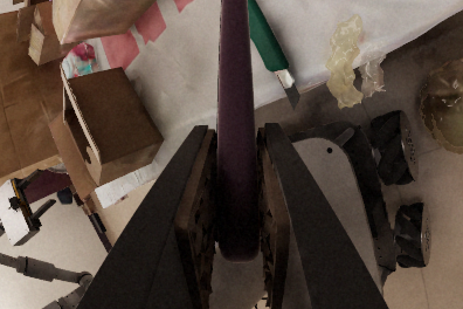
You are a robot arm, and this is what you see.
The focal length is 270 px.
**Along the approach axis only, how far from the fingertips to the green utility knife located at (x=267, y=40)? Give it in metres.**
0.23 m

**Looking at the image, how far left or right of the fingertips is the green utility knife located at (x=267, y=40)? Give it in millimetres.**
Right: 30 mm

